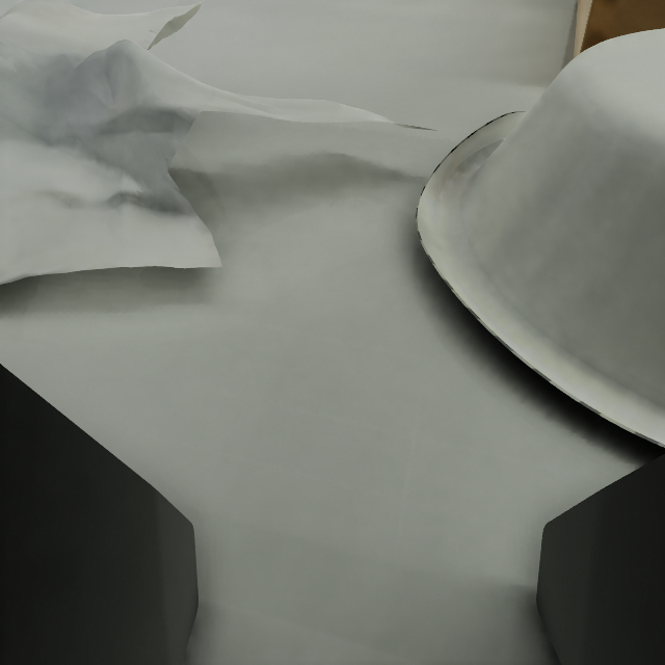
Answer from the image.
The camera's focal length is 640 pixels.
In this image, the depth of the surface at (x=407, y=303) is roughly thirteen centimetres.
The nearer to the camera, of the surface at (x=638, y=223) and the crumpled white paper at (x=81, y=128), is the surface at (x=638, y=223).
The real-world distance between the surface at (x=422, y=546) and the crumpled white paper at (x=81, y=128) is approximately twelve centimetres.
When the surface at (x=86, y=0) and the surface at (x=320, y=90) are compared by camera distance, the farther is the surface at (x=86, y=0).
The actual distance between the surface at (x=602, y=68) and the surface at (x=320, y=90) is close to twelve centimetres.
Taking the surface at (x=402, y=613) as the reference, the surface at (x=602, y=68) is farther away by five centimetres.
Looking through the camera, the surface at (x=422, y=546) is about nine centimetres away.
